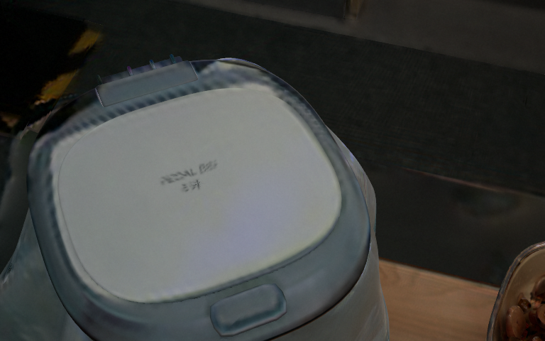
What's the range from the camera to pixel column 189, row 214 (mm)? Roughly 494 mm from the viewpoint.
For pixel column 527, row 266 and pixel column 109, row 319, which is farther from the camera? Pixel column 527, row 266, by depth.
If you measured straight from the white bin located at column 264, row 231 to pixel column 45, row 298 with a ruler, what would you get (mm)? Best guess: 137 mm.
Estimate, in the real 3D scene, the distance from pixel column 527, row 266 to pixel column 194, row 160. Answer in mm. Best guess: 272 mm.
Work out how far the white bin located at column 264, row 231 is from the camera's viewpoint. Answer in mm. Approximately 486 mm.
